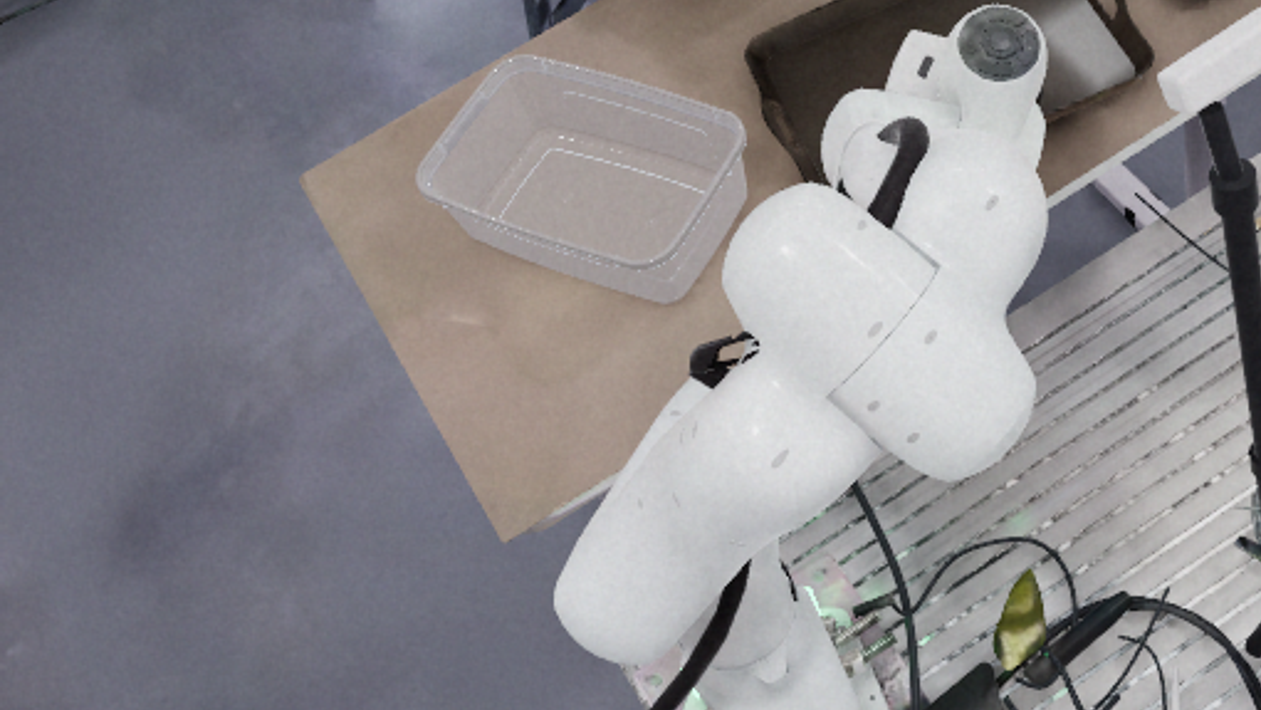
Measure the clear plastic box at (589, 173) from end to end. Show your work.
True size: about 33.5 cm
Endpoints: (447, 126), (733, 221)
Size in the image = sqrt((733 - 447)^2 + (221 - 126)^2) = 301 px
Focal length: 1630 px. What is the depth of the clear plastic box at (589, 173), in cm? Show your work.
Distance = focal length * true size / size in the image = 1630 * 33.5 / 301 = 181.4 cm
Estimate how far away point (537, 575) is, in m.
2.591
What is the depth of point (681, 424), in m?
1.121
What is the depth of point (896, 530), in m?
1.662
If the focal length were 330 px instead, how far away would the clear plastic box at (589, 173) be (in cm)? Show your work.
Distance = focal length * true size / size in the image = 330 * 33.5 / 301 = 36.7 cm
